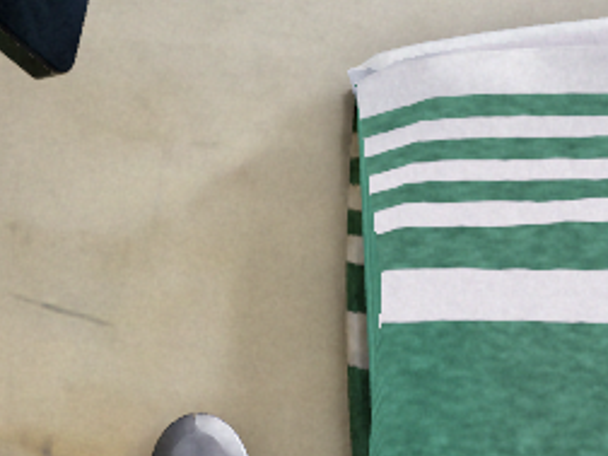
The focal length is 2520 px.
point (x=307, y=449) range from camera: 544mm.
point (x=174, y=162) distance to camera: 563mm.
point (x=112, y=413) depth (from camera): 547mm.
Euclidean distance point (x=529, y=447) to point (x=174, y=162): 103mm.
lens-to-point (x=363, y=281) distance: 549mm.
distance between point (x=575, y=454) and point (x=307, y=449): 58mm.
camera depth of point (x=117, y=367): 550mm.
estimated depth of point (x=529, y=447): 529mm.
